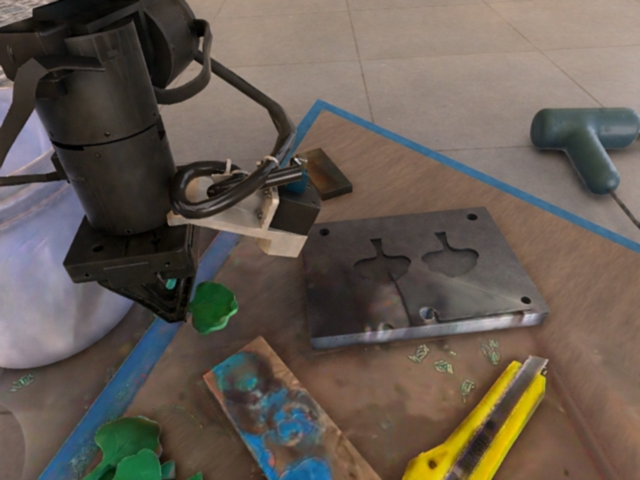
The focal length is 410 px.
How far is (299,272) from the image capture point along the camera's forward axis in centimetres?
40.8

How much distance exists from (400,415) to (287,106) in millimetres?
631

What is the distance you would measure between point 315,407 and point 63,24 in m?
0.258

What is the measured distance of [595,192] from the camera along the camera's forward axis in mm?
532

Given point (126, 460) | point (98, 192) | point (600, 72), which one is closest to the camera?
point (98, 192)

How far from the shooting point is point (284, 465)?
10.25 inches

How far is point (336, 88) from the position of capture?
0.833 m

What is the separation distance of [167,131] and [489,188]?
552mm

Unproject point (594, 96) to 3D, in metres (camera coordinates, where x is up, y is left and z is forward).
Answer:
(0.263, -0.503, 0.754)

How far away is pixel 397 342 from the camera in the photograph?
34.6cm

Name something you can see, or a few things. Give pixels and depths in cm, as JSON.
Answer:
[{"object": "yellow utility knife", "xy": [502, 422], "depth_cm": 28.3}, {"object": "grey metal mould plate", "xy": [414, 259], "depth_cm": 38.9}, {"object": "heat gun", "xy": [590, 142], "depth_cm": 55.7}, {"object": "wooden block", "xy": [272, 390], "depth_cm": 29.7}]

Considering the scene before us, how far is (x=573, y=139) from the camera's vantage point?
1.889 ft

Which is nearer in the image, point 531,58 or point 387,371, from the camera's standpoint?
point 387,371

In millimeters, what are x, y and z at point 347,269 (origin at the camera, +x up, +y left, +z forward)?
(-28, -25, 384)

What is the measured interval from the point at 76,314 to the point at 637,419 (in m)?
0.462

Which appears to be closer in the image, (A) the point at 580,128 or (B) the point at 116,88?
(B) the point at 116,88

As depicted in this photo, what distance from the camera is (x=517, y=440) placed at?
285mm

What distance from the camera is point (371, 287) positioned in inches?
14.44
